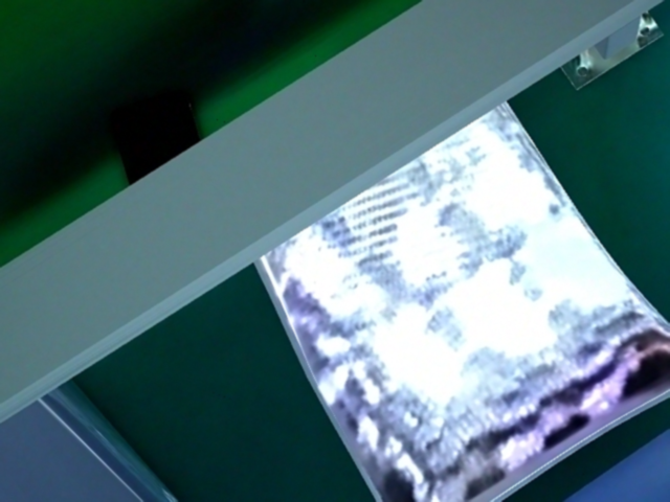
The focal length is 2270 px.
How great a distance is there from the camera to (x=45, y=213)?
7.451 feet

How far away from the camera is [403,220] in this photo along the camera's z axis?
2090 mm

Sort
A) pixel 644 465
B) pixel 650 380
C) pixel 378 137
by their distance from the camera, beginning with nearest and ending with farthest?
1. pixel 378 137
2. pixel 650 380
3. pixel 644 465

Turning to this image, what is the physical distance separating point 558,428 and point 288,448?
0.305 m

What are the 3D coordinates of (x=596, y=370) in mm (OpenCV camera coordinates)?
(232, 107, 2022)

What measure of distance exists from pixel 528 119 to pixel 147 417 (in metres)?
0.475

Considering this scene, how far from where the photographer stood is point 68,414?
2.017 m

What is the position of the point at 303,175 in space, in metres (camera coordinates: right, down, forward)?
(-0.016, -0.039, 1.156)

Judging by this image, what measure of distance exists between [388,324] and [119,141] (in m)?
0.380

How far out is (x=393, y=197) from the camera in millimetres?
2096

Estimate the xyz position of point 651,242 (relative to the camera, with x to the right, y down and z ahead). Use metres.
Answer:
(0.308, -0.009, 2.212)

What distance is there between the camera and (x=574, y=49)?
118.3 cm

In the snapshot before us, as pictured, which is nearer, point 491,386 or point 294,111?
point 294,111

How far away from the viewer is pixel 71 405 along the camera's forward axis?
2071 mm

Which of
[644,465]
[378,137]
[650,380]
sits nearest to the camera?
[378,137]

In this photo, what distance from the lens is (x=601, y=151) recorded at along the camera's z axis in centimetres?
223.4

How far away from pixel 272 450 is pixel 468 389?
0.252 meters

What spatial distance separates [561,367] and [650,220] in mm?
254

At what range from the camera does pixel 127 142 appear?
227.0 cm

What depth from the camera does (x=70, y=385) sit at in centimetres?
218.2

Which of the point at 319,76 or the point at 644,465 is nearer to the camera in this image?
the point at 319,76

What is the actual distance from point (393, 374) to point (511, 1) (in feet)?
2.986

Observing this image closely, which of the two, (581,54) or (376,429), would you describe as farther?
(581,54)
